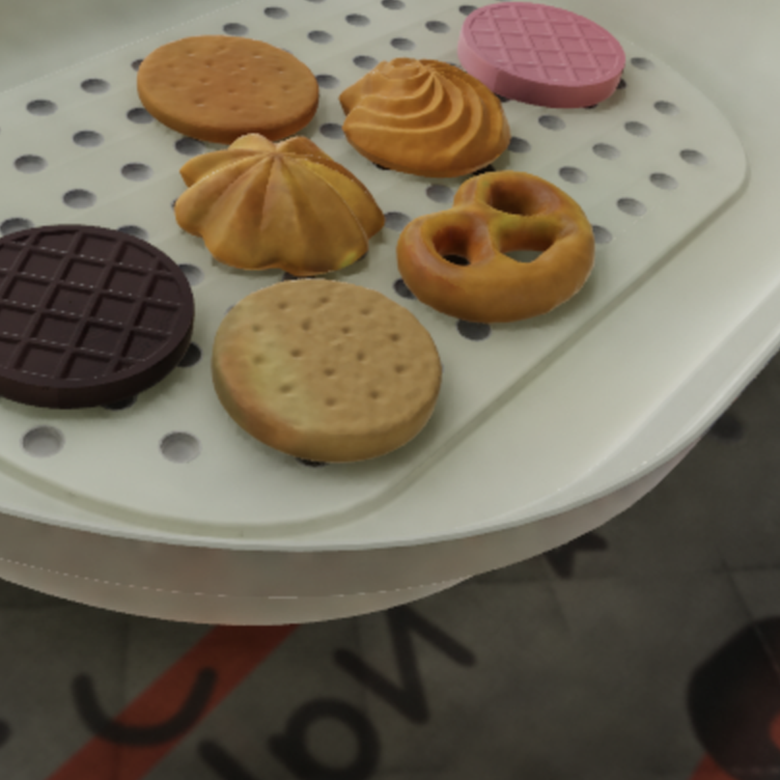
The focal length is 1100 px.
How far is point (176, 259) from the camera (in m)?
0.22
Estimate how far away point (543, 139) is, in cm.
27.0
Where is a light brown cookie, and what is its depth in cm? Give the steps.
Location: (344, 383)
Edge pixels: (212, 348), (439, 393)
Size in pixels = sqrt((439 - 212)**2 + (393 - 348)**2) = 231 px
Actual size ~ 4.1 cm
Depth = focal length * actual size / size in pixels = 1100 * 4.1 / 231 = 19.5 cm
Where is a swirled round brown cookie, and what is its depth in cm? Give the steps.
Location: (462, 138)
Edge pixels: (346, 117), (507, 117)
Size in pixels = 507 - 346 = 161 px
Actual size ~ 3.8 cm
Depth = focal length * actual size / size in pixels = 1100 * 3.8 / 161 = 26.0 cm
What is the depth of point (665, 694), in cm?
16.9
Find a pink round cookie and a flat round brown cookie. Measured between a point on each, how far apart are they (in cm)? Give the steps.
Pink round cookie: at (566, 82), depth ~ 27.8 cm
Flat round brown cookie: at (271, 89), depth ~ 26.1 cm
Offset across the image ~ 7.5 cm
Depth offset = 27.8 - 26.1 = 1.7 cm
Straight-line distance = sqrt(offset across the image**2 + depth offset**2) = sqrt(7.5**2 + 1.7**2) = 7.7 cm
